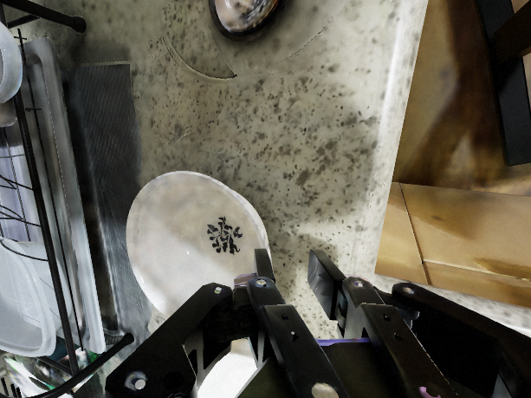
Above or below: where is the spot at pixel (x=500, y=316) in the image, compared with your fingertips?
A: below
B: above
A
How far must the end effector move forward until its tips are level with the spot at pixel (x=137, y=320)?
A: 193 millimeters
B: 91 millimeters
A
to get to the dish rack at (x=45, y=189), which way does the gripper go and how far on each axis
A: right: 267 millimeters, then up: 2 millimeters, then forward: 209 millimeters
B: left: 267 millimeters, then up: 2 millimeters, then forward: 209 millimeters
B
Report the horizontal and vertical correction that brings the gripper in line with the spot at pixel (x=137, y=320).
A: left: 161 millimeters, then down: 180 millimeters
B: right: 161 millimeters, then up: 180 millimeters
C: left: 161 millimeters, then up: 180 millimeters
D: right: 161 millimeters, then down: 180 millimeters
A
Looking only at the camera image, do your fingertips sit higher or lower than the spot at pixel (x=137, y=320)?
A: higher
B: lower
A
